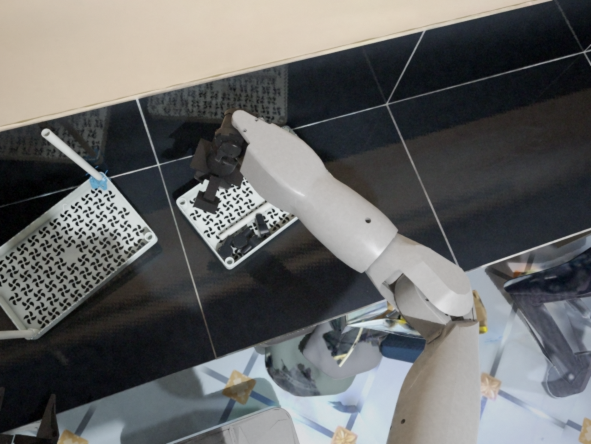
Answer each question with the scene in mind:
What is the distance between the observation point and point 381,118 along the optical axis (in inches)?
53.98

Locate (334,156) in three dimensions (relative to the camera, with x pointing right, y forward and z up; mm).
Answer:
(98, 1323, 164)

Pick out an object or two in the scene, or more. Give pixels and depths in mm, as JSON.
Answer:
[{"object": "white perforated tray", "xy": [104, 186], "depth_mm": 1178}]

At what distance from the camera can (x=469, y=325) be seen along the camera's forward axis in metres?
0.82

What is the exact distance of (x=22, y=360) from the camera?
1100mm

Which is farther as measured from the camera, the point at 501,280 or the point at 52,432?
the point at 501,280

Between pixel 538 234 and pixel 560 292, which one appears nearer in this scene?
pixel 538 234

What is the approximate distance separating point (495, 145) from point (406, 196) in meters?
0.29

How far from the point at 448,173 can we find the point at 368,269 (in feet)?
1.90

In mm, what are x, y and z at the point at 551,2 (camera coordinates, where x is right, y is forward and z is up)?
(569, 1179, 487)

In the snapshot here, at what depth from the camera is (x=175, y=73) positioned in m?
0.97

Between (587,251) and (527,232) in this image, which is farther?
(587,251)

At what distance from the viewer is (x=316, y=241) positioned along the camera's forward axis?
4.098ft

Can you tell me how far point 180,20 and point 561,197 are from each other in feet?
3.40

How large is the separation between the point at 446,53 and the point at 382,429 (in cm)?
133.5

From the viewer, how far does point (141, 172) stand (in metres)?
1.25

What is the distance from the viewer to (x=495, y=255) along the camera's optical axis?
1.29 meters

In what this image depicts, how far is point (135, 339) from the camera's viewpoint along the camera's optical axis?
113.6 centimetres
